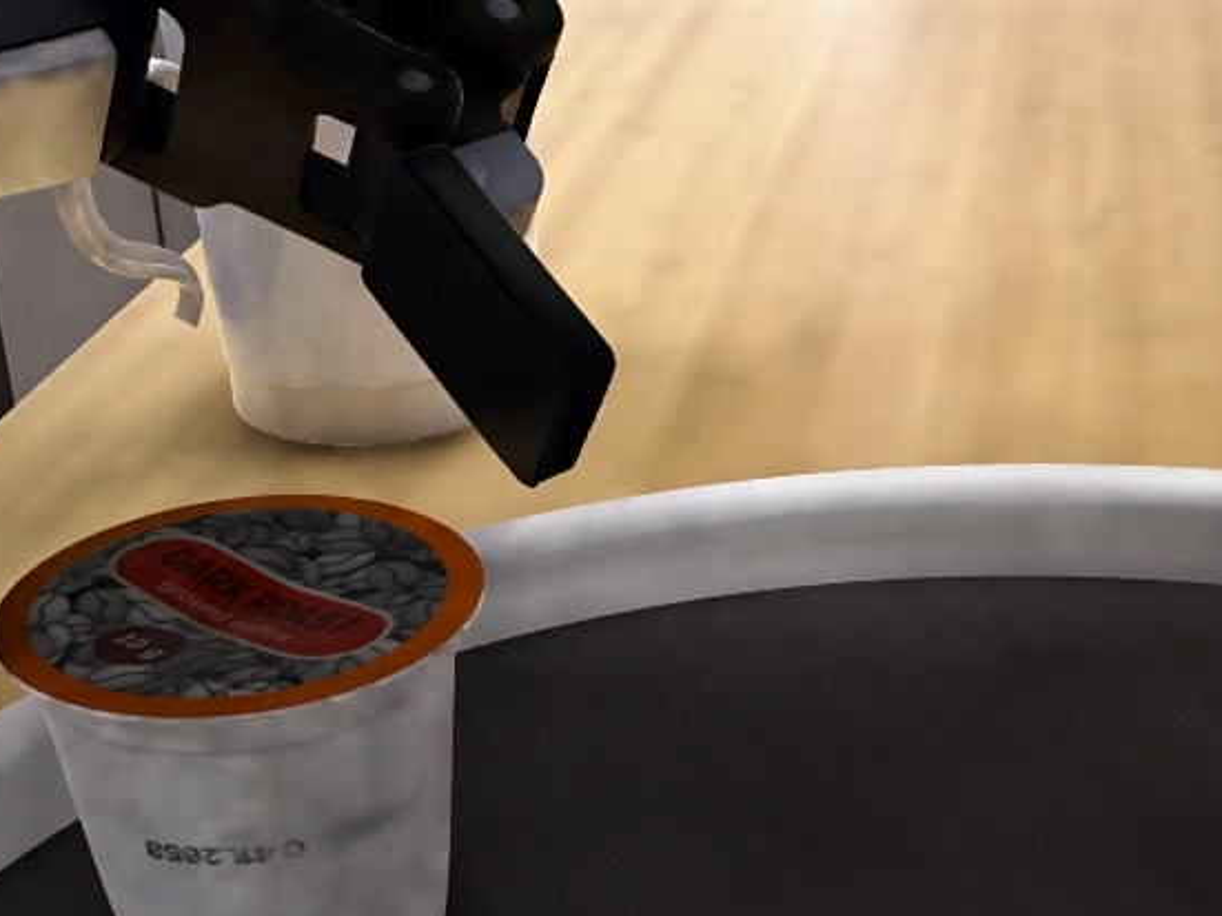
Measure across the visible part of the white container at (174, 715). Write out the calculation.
Actual size: about 4.1 cm
Edges: (86, 837), (454, 672)
Size in the image = sqrt((454 - 86)^2 + (837 - 672)^2) = 403 px
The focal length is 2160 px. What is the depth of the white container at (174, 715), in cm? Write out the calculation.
Depth = focal length * actual size / size in the image = 2160 * 4.1 / 403 = 22.0 cm
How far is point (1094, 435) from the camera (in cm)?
40.0
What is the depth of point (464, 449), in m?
0.421
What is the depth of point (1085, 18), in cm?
67.5
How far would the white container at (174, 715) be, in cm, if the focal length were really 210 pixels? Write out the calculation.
Depth = focal length * actual size / size in the image = 210 * 4.1 / 403 = 2.1 cm
